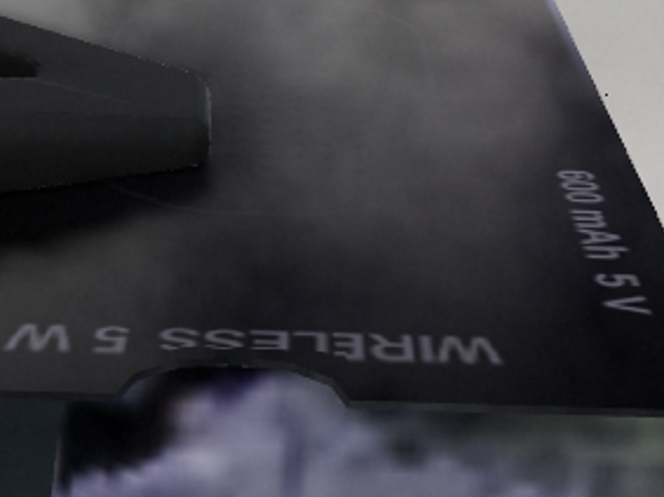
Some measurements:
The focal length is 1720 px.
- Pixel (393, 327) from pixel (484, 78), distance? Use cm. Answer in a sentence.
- Measured point to point, pixel (393, 327) and pixel (484, 78) are 5.6cm apart.
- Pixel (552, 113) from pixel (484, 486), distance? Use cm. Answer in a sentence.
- Measured point to point, pixel (552, 113) and pixel (484, 486) are 5.2cm apart.
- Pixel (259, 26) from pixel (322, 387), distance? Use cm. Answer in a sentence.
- Measured point to point, pixel (259, 26) and pixel (322, 387) are 7.4cm apart.
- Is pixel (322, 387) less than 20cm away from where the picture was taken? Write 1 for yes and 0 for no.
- 1
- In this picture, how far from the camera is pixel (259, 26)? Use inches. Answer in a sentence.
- The z-distance from the camera to pixel (259, 26) is 7.2in.
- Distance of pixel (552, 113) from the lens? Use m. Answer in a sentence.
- The range from the camera to pixel (552, 113) is 0.161m.
